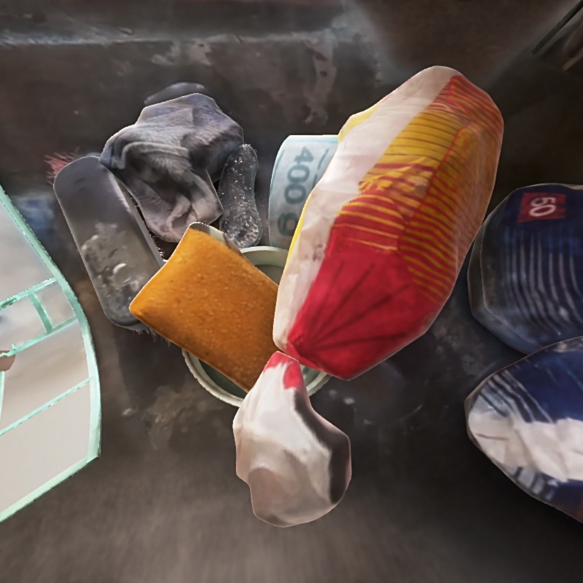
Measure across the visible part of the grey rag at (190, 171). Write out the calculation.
Actual size ≈ 12.1 cm
Edges: (143, 109), (222, 214)
Apparent size = √((222 − 143)² + (214 − 109)²) = 131 px
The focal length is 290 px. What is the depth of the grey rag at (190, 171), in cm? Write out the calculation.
Distance = focal length × actual size ÷ apparent size = 290 × 12.1 ÷ 131 = 26.8 cm
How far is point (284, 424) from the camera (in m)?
0.125
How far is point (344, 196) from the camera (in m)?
0.176
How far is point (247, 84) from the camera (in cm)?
29.9
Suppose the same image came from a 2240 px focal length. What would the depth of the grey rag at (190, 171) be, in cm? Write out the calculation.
Distance = focal length × actual size ÷ apparent size = 2240 × 12.1 ÷ 131 = 206.9 cm
